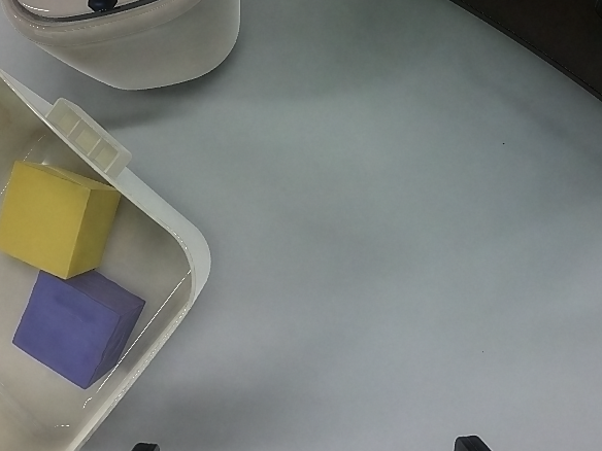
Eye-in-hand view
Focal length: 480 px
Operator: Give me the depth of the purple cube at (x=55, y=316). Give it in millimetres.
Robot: Approximately 279 millimetres
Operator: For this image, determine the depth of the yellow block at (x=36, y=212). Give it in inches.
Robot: Approximately 10.8 inches
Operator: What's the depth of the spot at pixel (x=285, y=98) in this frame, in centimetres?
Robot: Approximately 34.4 centimetres
